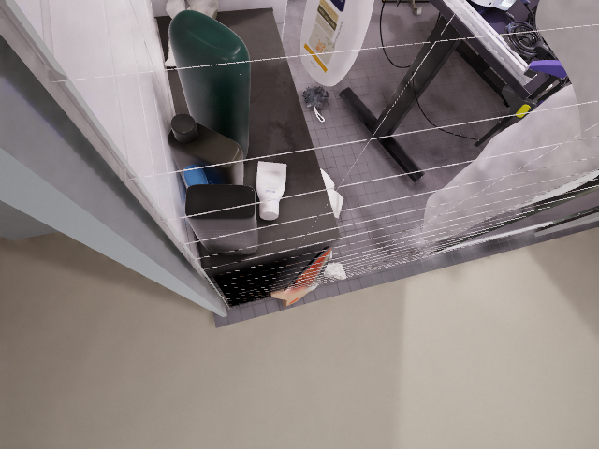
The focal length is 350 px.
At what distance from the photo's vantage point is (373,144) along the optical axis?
1.687 m

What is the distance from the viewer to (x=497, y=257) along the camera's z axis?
166.5 cm

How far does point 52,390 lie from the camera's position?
4.091 feet

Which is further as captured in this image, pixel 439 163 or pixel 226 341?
pixel 439 163

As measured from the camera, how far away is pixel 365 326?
147.8cm

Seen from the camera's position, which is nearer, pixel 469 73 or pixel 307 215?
pixel 307 215

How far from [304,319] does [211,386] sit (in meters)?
0.439

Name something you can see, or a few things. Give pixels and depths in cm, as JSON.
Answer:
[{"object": "white tube", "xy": [274, 181], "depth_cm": 52.5}, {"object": "dark bath puff", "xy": [314, 96], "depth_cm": 161.3}]

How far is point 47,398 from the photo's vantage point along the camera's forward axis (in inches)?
48.75

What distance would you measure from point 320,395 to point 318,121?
120.4 centimetres

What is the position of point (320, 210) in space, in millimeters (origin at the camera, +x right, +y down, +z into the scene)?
(32, -22, 537)

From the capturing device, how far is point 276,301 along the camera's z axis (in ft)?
4.587

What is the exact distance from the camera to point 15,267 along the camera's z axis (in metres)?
1.342

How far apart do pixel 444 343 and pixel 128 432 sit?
128.4 cm

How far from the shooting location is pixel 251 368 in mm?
1366

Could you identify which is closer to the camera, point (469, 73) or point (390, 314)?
point (390, 314)

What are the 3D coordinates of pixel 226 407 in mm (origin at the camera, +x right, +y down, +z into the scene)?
(-277, 690, 1314)

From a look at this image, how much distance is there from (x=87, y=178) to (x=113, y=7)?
0.148 metres
